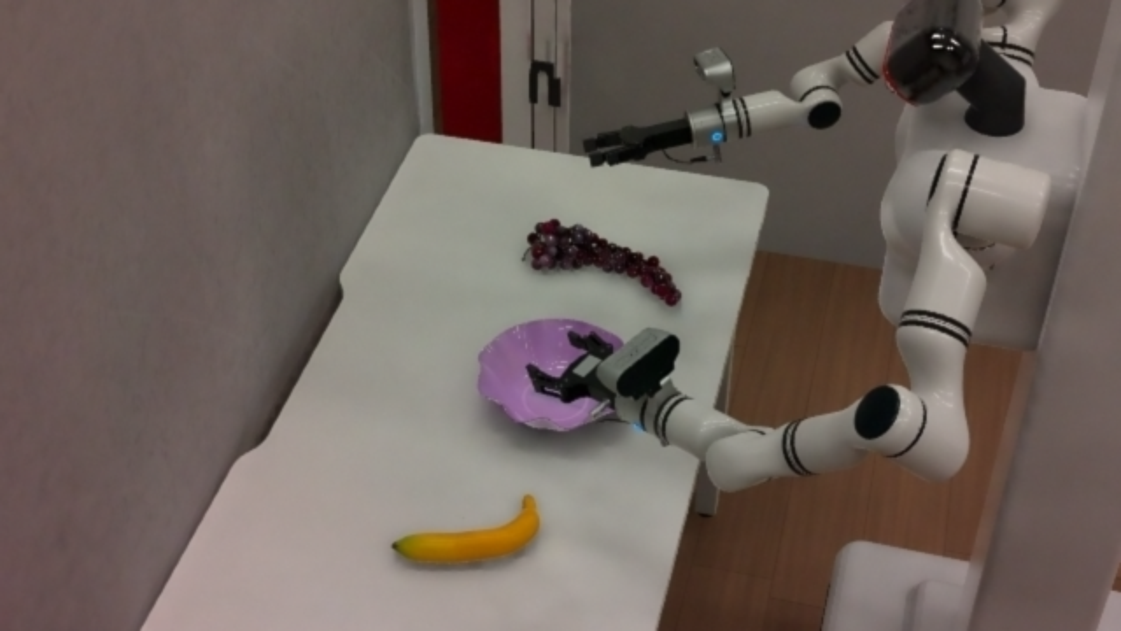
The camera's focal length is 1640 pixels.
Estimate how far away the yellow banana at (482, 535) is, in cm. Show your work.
Real size ≈ 16.9 cm
Edge pixels: (412, 560), (539, 517)
Size in pixels = √((539 - 412)² + (560 - 517)²) = 134 px
Distance = focal length · real size / size in pixels = 1640 · 16.9 / 134 = 206.8 cm
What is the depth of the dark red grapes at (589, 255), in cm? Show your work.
Real size ≈ 23.4 cm
Edge pixels: (527, 238), (672, 278)
Size in pixels = √((672 - 527)² + (278 - 238)²) = 150 px
Distance = focal length · real size / size in pixels = 1640 · 23.4 / 150 = 255.8 cm
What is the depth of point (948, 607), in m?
2.52
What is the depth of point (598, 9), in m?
3.45
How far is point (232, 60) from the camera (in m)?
1.99
